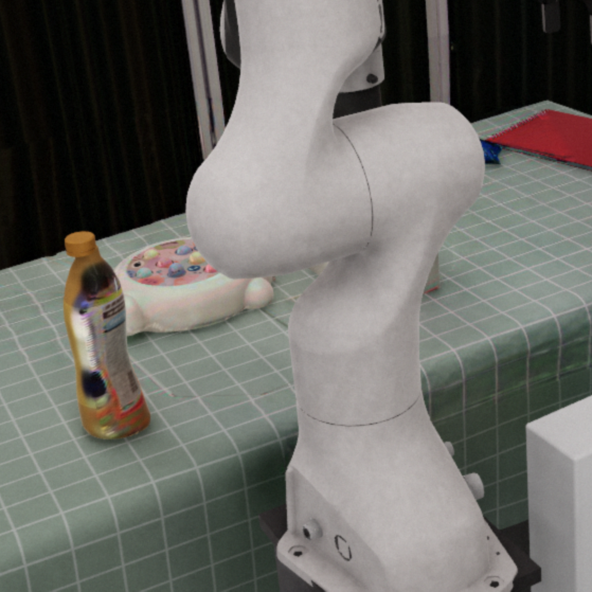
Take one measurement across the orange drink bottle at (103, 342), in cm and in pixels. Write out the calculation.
Physical size ≈ 5.8 cm
Opposite edges: (71, 350), (126, 338)
Size in the image = √((126 − 71)² + (350 − 338)²) = 56 px
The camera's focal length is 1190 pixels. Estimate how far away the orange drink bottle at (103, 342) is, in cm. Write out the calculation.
Distance from the camera = focal length × physical size / size in the image = 1190 × 5.8 / 56 = 123.2 cm
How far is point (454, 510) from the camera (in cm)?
98.9
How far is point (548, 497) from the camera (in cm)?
117.4
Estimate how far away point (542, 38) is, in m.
2.242
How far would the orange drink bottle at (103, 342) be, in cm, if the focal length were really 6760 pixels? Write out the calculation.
Distance from the camera = focal length × physical size / size in the image = 6760 × 5.8 / 56 = 700.1 cm
